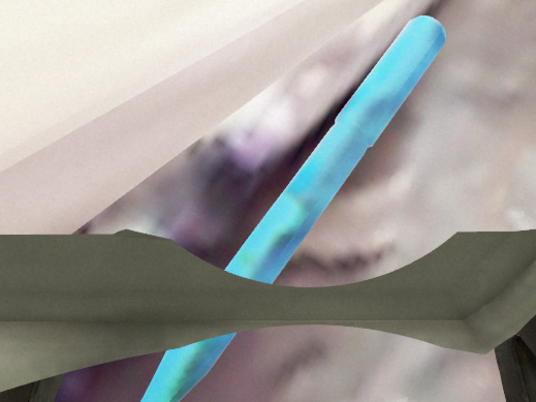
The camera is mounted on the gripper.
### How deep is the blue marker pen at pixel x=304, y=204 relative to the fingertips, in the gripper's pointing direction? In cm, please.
About 1.7 centimeters.

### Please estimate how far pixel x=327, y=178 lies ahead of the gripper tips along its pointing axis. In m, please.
About 0.022 meters.

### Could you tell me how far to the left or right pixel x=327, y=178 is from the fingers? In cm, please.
1.0 centimeters right.

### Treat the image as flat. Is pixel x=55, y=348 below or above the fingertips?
Below.

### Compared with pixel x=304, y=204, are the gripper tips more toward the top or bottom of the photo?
Bottom.

